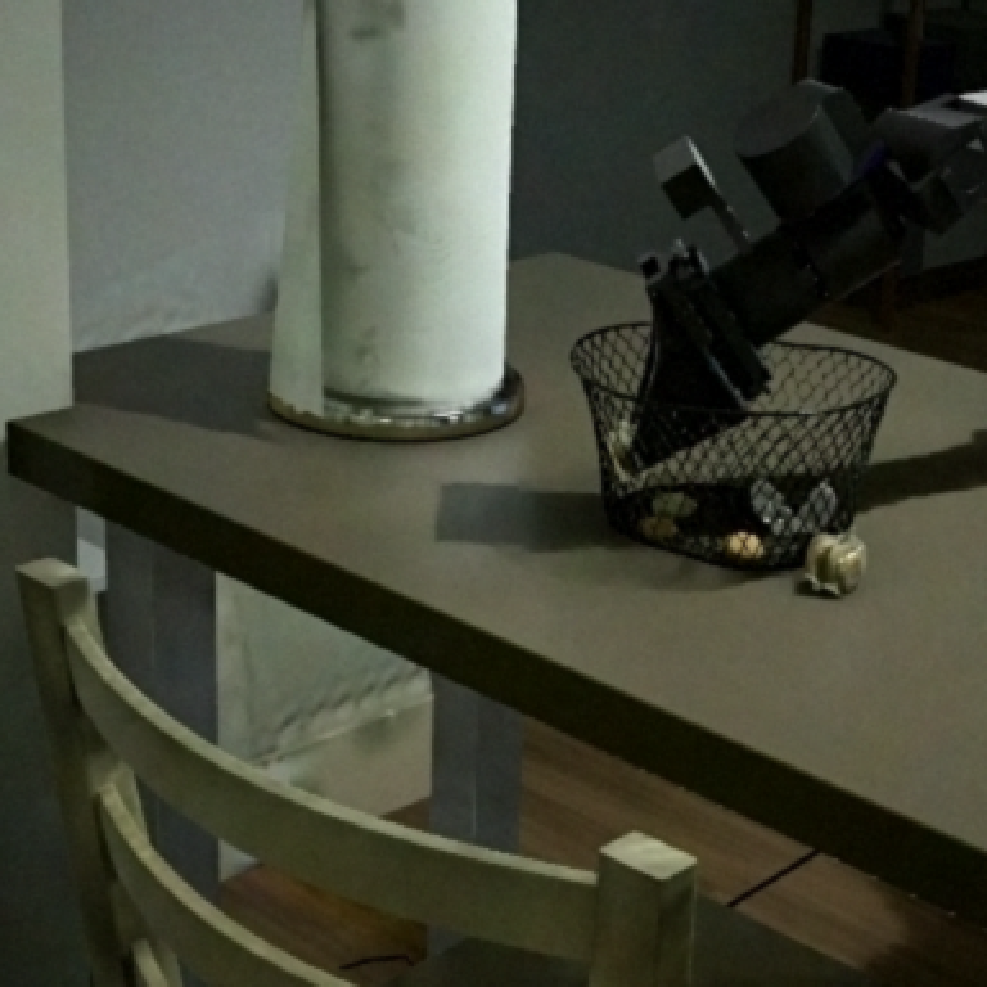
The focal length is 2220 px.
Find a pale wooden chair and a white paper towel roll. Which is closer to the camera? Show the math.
Pale wooden chair: pixel (302, 831), depth ≈ 98.9 cm
White paper towel roll: pixel (397, 73), depth ≈ 143.5 cm
Depths: 98.9 < 143.5
Closer: pale wooden chair
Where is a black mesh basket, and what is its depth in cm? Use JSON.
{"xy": [623, 510], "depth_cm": 135.0}
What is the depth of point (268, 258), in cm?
251.4
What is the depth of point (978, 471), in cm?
151.2
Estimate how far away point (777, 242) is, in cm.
131.8
